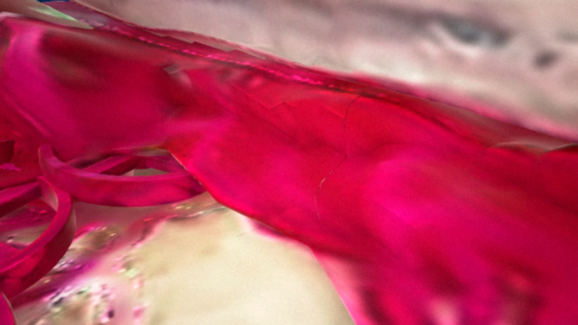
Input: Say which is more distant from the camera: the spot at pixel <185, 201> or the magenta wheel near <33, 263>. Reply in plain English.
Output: I'd go with the spot at pixel <185, 201>.
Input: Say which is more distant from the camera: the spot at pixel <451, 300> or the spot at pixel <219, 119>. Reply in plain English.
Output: I'd go with the spot at pixel <219, 119>.
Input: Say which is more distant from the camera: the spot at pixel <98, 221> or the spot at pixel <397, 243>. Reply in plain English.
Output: I'd go with the spot at pixel <98, 221>.
